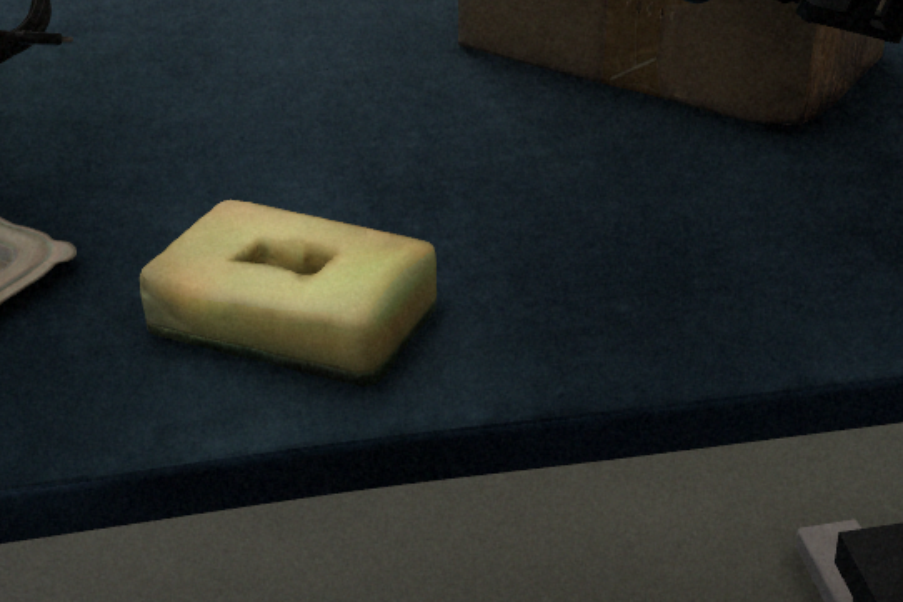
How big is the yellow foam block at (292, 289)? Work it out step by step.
Real span ~ 12.0 cm
Endpoints: (156, 256), (425, 321)
Span in pixels = sqrt((425 - 156)**2 + (321 - 256)**2) = 277 px
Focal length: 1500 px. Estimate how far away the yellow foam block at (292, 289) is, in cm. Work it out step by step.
Depth = focal length * real span / span in pixels = 1500 * 12.0 / 277 = 65.0 cm
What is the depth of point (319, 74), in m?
0.89
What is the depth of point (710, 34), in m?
0.84
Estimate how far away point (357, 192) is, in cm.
77.4
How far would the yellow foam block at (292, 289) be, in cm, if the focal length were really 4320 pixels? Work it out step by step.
Depth = focal length * real span / span in pixels = 4320 * 12.0 / 277 = 187.1 cm
